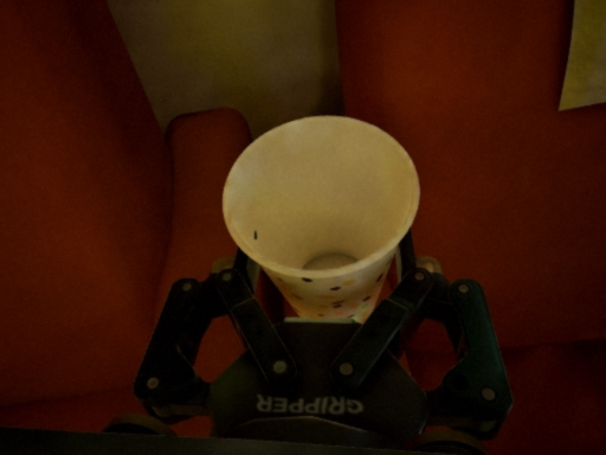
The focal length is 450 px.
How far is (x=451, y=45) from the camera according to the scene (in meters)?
0.216

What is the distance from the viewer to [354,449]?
0.071 m

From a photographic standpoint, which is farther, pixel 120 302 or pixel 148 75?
pixel 148 75

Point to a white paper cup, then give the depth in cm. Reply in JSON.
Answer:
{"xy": [321, 234], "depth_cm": 28.9}

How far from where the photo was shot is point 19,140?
0.243 meters

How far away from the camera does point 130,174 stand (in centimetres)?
29.3

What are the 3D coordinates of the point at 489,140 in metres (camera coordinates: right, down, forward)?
(0.102, -0.048, 0.245)

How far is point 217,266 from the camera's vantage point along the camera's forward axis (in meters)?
0.222

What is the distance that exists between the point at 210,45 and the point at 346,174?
235 mm

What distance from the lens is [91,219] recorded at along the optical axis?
11.07 inches

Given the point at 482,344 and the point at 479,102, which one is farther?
the point at 479,102

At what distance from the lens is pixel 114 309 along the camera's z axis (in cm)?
33.2

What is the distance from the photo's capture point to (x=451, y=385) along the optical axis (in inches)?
6.33

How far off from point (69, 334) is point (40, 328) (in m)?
0.020

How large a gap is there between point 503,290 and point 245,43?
0.304 meters

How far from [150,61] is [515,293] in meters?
0.367

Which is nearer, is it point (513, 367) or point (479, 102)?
point (479, 102)

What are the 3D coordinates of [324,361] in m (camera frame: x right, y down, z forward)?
(0.009, 0.053, 0.175)
